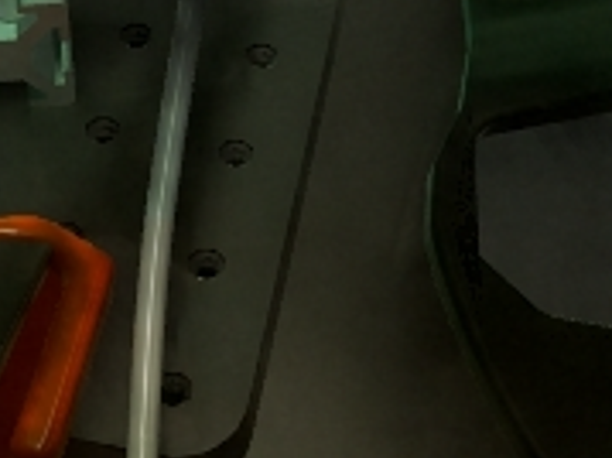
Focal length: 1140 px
Question: Camera-to-spot at (504, 83) range?
Answer: 235 mm

Question: Camera-to-spot at (76, 346) range?
Answer: 173 mm

Question: Camera-to-spot at (329, 340) range?
Answer: 204 mm

Question: Camera-to-spot at (360, 46) range?
Answer: 248 mm

